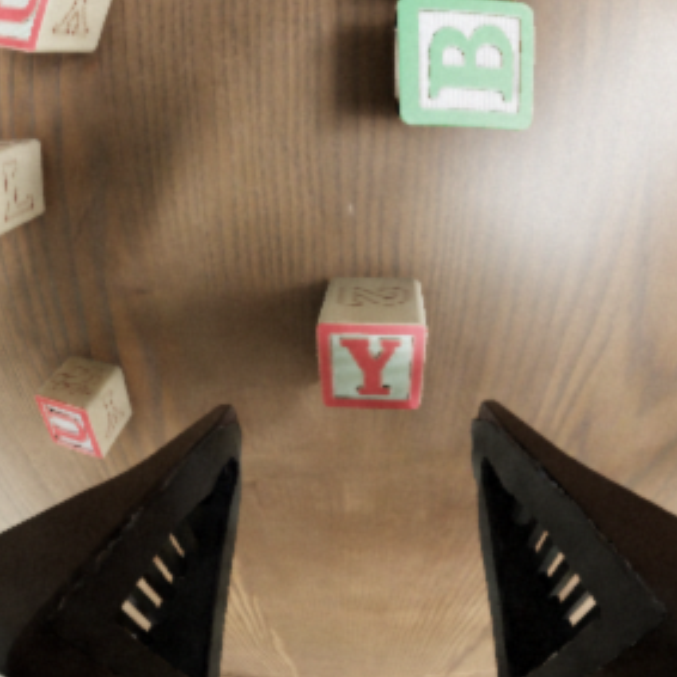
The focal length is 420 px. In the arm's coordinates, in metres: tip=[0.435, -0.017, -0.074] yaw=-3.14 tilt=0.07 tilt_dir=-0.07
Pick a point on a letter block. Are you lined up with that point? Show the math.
Letter block: pixel (482, 70)
Going straight down, the gripper lands at: (362, 367)
Offset right in the picture ≈ 0.027 m
Offset up in the picture ≈ 0.078 m
Picture right, in the arm's axes = (cos(yaw), sin(yaw)) = (cos(-3.14), sin(-3.14)) = (-1.000, -0.002)
Picture up, in the arm's axes = (-sin(yaw), cos(yaw)) = (0.002, -1.000)
Move = offset right × picture right + offset up × picture up = 0.027 × (-1.000, -0.002) + 0.078 × (0.002, -1.000) = (-0.027, -0.078) m
New position = tip + move = (0.435, -0.017) + (-0.027, -0.078) = (0.408, -0.095) m
Length of the move = √((-0.027)² + (-0.078)²) = 0.083 m
Lined up (within 0.02 m)? 0.083 ≥ 0.02, so no
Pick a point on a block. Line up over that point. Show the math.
Block: pixel (8, 187)
Going straight down, the gripper lands at: (362, 367)
Offset right in the picture ≈ -0.122 m
Offset up in the picture ≈ 0.059 m
Picture right, in the arm's axes = (cos(yaw), sin(yaw)) = (cos(-3.14), sin(-3.14)) = (-1.000, -0.002)
Picture up, in the arm's axes = (-sin(yaw), cos(yaw)) = (0.002, -1.000)
Move = offset right × picture right + offset up × picture up = -0.122 × (-1.000, -0.002) + 0.059 × (0.002, -1.000) = (0.122, -0.059) m
New position = tip + move = (0.435, -0.017) + (0.122, -0.059) = (0.557, -0.076) m
Length of the move = √(0.122² + (-0.059)²) = 0.136 m
Lined up before moving (within 0.02 m)? 0.136 ≥ 0.02, so no
